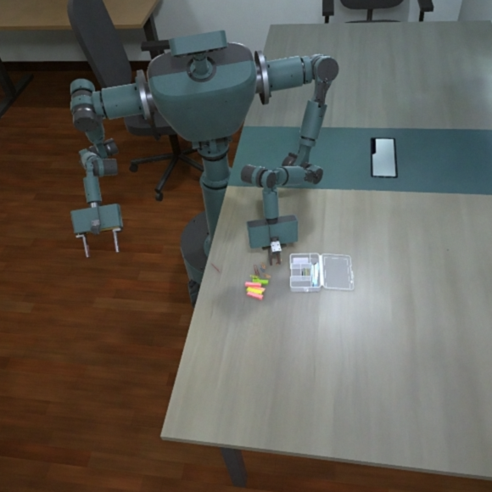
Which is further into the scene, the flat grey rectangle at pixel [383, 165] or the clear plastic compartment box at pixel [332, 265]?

The flat grey rectangle.

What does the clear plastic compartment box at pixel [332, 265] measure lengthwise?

0.20 meters.

